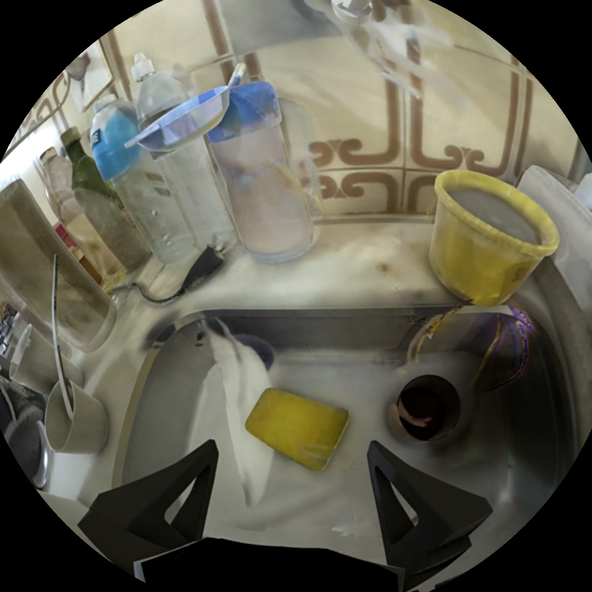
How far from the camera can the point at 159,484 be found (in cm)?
5.1

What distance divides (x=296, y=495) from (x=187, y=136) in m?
0.334

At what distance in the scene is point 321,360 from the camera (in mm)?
283

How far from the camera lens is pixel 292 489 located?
0.624 feet

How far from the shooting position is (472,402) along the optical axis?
0.204 meters

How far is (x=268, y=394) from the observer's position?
0.821ft

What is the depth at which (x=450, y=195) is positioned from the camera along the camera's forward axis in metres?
0.150

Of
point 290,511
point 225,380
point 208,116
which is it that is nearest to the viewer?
point 208,116

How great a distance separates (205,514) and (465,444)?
285 mm

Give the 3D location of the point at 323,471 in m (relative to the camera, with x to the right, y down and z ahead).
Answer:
(0.032, 0.201, 0.200)

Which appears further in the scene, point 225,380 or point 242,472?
point 225,380

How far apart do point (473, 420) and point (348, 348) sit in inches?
7.96

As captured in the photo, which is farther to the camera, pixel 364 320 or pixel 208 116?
pixel 364 320

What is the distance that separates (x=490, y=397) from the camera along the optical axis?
0.195 m

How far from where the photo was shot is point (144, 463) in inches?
6.18

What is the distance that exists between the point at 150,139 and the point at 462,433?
0.394m

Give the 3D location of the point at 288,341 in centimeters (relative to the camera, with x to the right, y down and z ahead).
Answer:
(-0.9, 5.6, 27.2)
